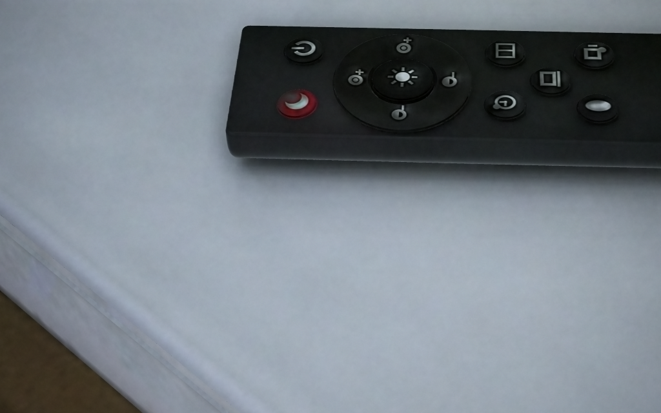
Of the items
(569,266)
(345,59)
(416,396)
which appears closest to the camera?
(416,396)

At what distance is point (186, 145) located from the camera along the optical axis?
0.436m

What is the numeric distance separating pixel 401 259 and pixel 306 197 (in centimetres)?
2.9

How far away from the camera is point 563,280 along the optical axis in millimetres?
401

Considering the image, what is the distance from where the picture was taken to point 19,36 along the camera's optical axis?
46.7 centimetres

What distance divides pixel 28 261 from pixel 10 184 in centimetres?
1.8

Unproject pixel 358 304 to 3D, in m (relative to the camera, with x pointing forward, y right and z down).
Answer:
(0.397, 0.006, 0.021)

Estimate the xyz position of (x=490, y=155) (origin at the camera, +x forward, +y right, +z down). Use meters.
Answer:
(0.416, 0.035, -0.011)

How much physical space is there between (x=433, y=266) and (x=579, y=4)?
9.8 cm

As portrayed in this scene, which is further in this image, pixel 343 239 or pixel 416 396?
pixel 343 239

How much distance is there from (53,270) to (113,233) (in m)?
0.016

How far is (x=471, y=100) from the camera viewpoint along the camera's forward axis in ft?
1.383

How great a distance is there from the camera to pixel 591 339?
388mm

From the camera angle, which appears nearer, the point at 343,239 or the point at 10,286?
the point at 343,239

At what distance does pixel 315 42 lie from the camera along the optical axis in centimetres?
43.6

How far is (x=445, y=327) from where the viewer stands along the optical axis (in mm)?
392

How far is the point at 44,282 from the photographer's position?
42.7 centimetres
